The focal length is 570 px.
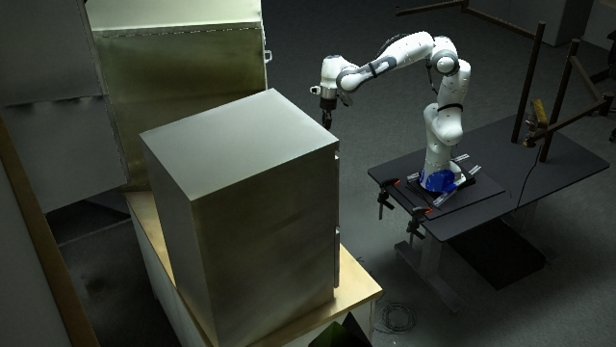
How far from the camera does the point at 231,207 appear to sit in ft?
5.109

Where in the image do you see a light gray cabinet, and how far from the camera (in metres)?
(255, 239), 1.677 metres

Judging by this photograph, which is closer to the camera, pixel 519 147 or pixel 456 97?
pixel 456 97

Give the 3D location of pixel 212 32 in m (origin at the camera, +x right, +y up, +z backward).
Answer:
(-0.359, 0.528, -2.143)

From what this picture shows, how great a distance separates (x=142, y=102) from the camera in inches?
90.65

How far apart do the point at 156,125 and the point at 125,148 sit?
7.22 inches

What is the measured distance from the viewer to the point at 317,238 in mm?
1841

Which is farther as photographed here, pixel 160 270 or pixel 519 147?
pixel 519 147

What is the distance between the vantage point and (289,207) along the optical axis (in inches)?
66.53

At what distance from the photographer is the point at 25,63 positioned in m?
1.524

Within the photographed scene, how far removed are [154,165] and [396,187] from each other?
143.1cm

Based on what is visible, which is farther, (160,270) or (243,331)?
(160,270)

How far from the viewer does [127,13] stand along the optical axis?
2221mm

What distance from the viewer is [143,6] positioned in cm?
227.9

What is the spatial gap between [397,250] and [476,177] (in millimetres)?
756

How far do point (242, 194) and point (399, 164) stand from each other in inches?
61.42

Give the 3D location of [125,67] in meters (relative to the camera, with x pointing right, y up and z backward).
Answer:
(-0.703, 0.406, -2.204)

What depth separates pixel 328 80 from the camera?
245.4 cm
